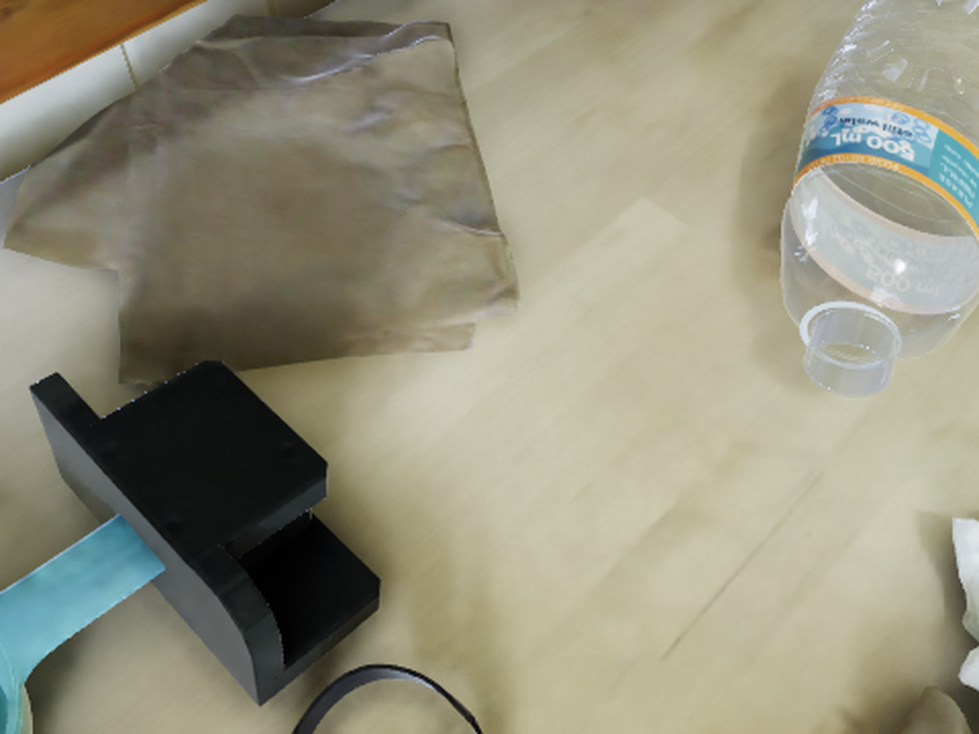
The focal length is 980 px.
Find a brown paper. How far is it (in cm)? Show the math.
Location: (321, 139)
Opposite edges: (8, 220), (485, 167)
Apparent span = sqrt((485 - 8)^2 + (220 - 167)^2) = 480 px
Real span ≈ 18.5 cm
Depth = focal length * real span / apparent span = 980 * 18.5 / 480 = 37.8 cm
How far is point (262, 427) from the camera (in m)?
0.269
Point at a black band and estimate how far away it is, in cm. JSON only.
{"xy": [355, 682], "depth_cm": 25.9}
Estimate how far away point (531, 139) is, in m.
0.405
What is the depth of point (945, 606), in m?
0.285
